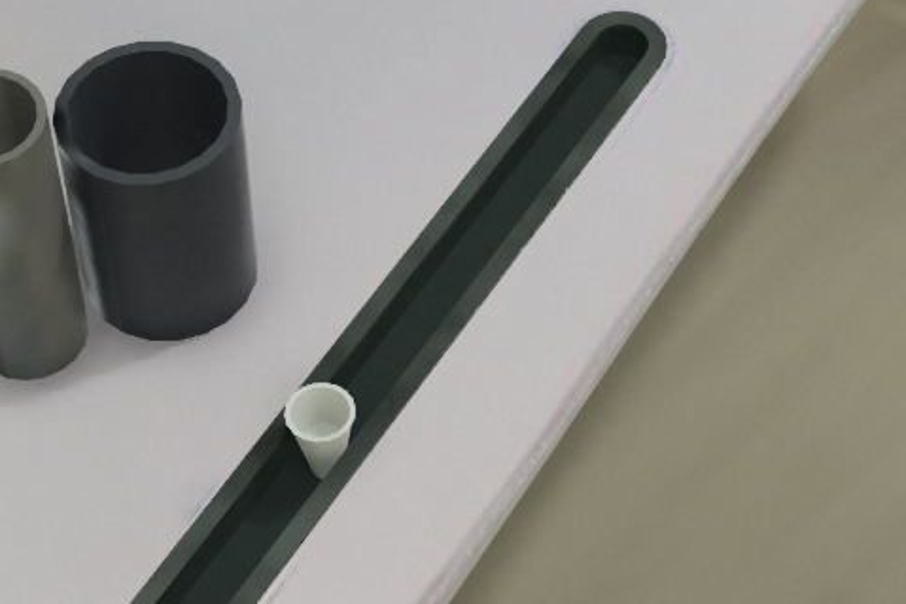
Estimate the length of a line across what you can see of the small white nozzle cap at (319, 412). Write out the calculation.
True size ≈ 1.6 cm
Endpoints: (305, 386), (342, 452)
Size in pixels = √((342 − 305)² + (452 − 386)²) = 76 px
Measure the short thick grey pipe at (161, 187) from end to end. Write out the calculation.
True size ≈ 6.9 cm
Endpoints: (133, 43), (190, 336)
Size in pixels = √((190 − 133)² + (336 − 43)²) = 298 px
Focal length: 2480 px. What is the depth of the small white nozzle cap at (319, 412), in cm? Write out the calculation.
Distance from the camera = focal length × true size ÷ size in pixels = 2480 × 1.6 ÷ 76 = 52.2 cm
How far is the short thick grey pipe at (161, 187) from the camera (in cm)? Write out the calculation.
Distance from the camera = focal length × true size ÷ size in pixels = 2480 × 6.9 ÷ 298 = 57.4 cm
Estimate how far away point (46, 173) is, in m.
0.515
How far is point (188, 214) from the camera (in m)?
0.531
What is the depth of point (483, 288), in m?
0.570
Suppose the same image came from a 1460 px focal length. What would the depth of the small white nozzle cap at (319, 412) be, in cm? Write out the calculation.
Distance from the camera = focal length × true size ÷ size in pixels = 1460 × 1.6 ÷ 76 = 30.7 cm
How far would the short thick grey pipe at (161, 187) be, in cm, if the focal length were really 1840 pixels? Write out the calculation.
Distance from the camera = focal length × true size ÷ size in pixels = 1840 × 6.9 ÷ 298 = 42.6 cm
